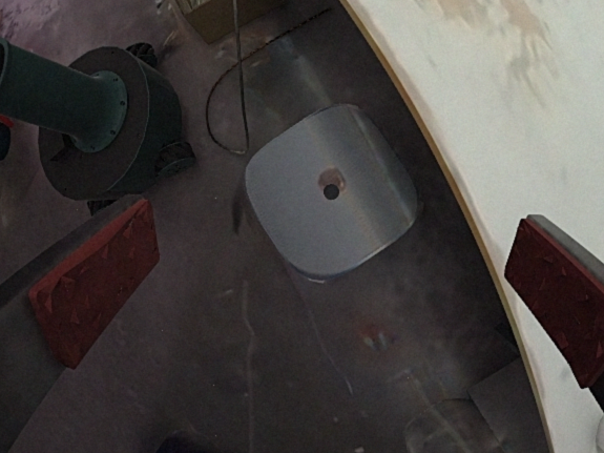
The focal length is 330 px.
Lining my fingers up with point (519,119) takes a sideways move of 0.164 metres right.
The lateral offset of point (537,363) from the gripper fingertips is 0.204 metres right.
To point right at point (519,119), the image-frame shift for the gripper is up.
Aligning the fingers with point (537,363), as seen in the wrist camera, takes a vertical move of 0.205 metres down.
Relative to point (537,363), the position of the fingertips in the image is higher.
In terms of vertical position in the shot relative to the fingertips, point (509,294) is further down.
